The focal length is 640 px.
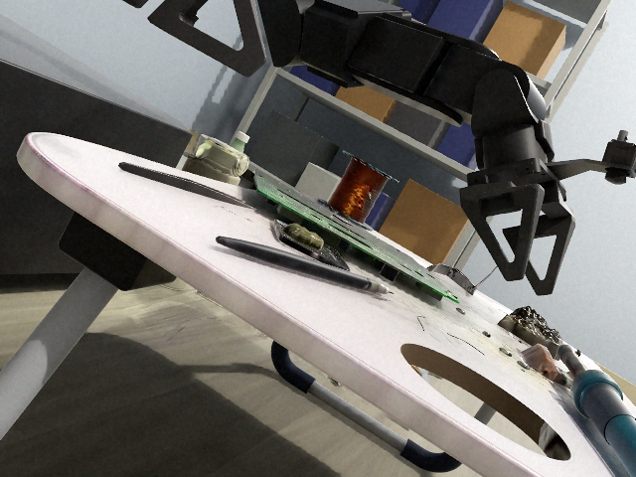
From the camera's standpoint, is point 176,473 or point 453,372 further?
point 176,473

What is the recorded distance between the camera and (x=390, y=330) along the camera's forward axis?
308mm

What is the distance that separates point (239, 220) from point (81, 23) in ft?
6.040

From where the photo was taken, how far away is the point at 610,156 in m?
0.544

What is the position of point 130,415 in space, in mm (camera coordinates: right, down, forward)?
(-178, 169, 608)

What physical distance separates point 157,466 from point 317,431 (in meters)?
0.282

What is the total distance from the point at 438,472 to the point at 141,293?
48.1 cm

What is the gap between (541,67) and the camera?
2.336m

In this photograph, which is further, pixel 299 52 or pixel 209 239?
pixel 299 52

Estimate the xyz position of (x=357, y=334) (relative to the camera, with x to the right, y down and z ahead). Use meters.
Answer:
(0.016, 0.040, 0.267)

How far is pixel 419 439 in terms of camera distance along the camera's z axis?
0.963m

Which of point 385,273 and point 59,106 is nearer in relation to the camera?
point 385,273

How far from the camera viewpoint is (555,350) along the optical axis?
536mm

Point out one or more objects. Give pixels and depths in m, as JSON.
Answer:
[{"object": "green circuit board", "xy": [312, 213], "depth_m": 0.486}, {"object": "black rosin tray", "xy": [305, 246], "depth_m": 0.386}, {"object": "soldering iron", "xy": [595, 401], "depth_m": 0.339}, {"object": "black hobby knife", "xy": [349, 278], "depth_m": 0.345}]

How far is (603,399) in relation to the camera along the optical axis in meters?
0.335

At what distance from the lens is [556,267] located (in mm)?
606

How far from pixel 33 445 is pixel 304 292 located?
0.329m

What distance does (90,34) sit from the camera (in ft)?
6.597
